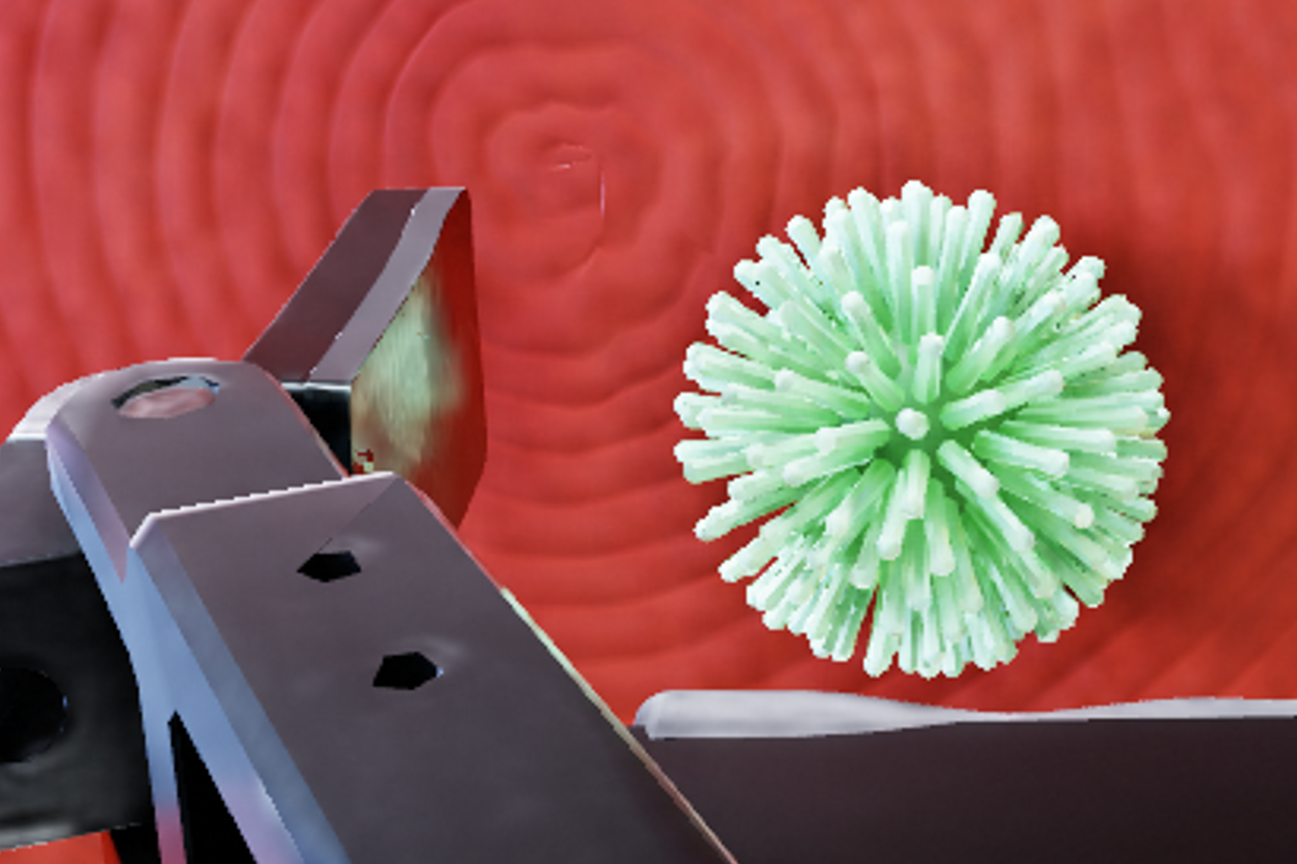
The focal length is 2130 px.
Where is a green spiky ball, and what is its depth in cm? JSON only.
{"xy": [906, 485], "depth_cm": 14.9}
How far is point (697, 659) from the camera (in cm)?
18.4
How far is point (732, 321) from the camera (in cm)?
16.1
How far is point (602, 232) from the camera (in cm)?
17.9
